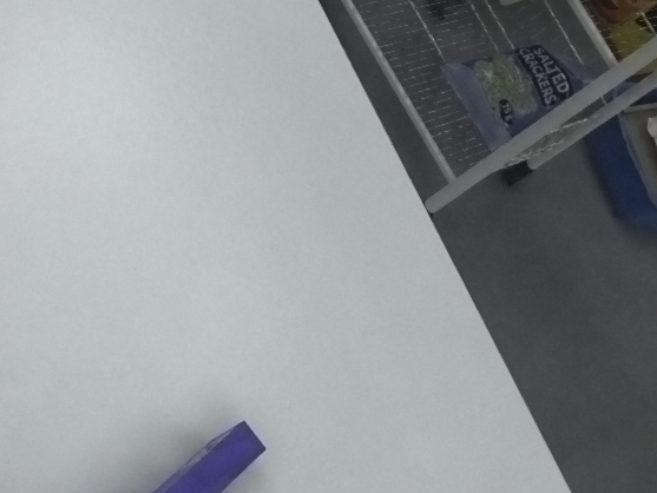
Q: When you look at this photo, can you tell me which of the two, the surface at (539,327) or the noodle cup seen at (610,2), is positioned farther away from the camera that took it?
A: The surface at (539,327).
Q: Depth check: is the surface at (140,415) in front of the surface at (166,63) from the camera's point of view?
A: Yes.
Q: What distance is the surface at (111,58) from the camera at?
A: 0.394 m.
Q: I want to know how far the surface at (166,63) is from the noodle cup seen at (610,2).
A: 1.099 m.
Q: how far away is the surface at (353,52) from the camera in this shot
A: 1.739 m.
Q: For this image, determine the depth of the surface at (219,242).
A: 0.388 m.
